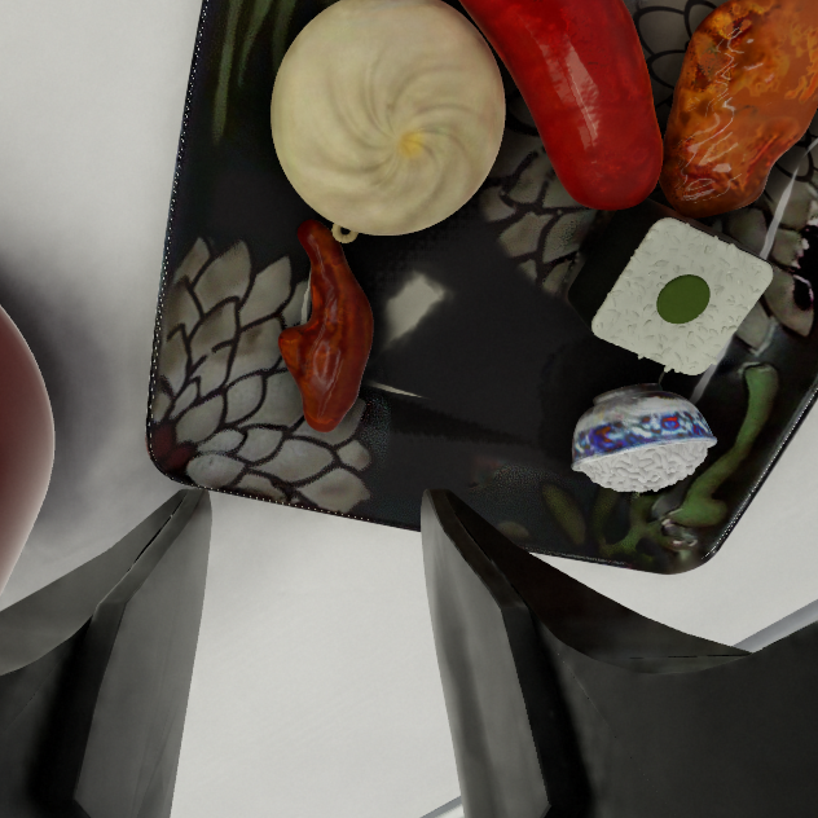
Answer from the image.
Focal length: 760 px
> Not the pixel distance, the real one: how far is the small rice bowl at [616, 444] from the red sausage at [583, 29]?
114 mm
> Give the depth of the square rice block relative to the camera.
208 mm
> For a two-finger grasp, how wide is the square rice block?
46 mm
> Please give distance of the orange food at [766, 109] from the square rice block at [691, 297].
50 mm
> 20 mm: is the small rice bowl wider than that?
yes
